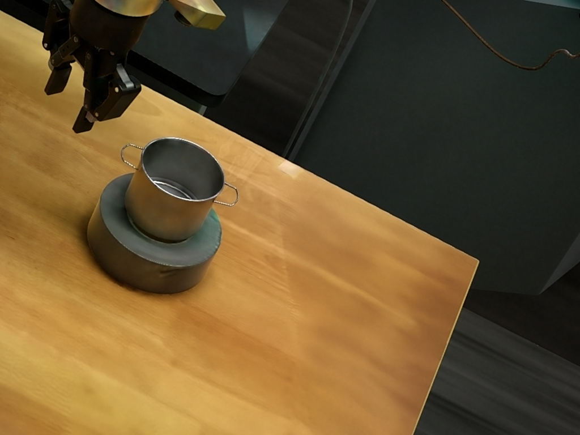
distance from the point at <121, 11> to the silver pot near <187, 174>? Answer: about 31 cm
Along the viewing direction, how far away is the point at <239, 189>? Answer: about 253 cm
Looking at this photo, what's the depth of the silver pot near <187, 174>? Answer: about 240 cm
Please tell me the depth of the point at <60, 265> as seen from the camera. Answer: about 234 cm
Tell me: the point at <121, 11> or the point at <26, 124>, which is nearer the camera? Answer: the point at <121, 11>
quick q: the point at <506, 395> farther from cam than the point at <235, 333>? Answer: yep
